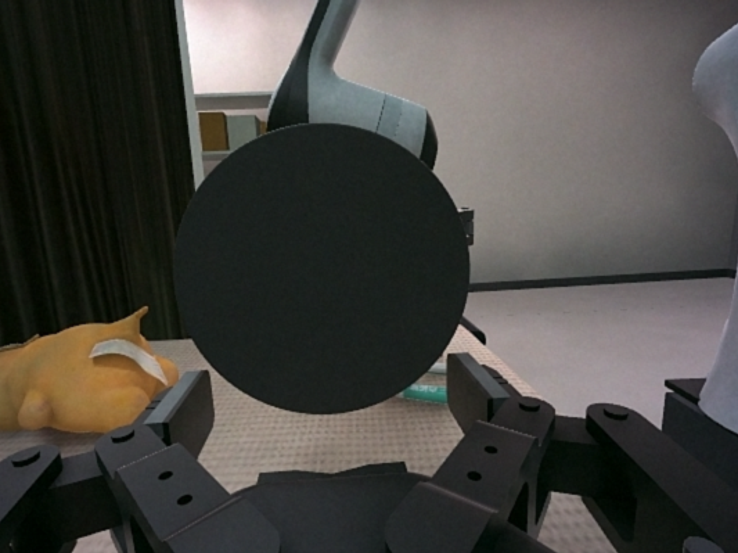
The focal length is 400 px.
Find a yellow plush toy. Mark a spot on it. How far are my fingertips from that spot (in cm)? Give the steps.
Where the fingertips would meet: at (330, 379), depth ≈ 15.1 cm
Yellow plush toy: at (78, 394), depth ≈ 37.1 cm
Ahead = object depth − fingertip depth = 37.1 − 15.1 = 22.0 cm
Right of the fingertips ≈ -24.4 cm
Down from the fingertips ≈ 7.0 cm
Distance = √(ahead² + right² + down²) = √(22.0² + (-24.4)² + 7.0²) = 33.6 cm
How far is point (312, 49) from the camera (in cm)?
38.2
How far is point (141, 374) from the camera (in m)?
0.412
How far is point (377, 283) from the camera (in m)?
0.114
